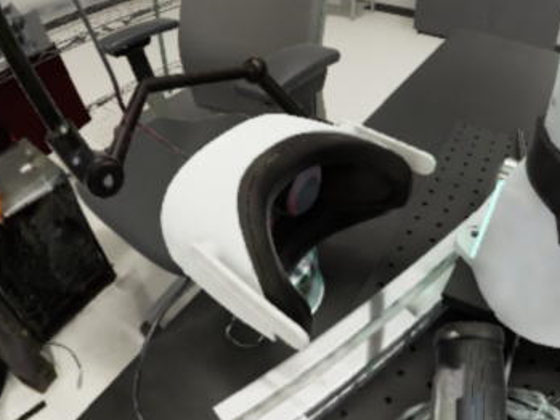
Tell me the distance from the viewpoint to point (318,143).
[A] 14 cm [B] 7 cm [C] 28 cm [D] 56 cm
[C] 28 cm
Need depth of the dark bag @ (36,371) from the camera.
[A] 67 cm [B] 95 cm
[B] 95 cm
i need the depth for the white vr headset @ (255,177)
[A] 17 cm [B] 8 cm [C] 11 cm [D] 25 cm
[D] 25 cm
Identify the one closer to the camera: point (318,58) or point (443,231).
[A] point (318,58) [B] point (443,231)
[B] point (443,231)
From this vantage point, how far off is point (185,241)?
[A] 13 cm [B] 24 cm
[B] 24 cm
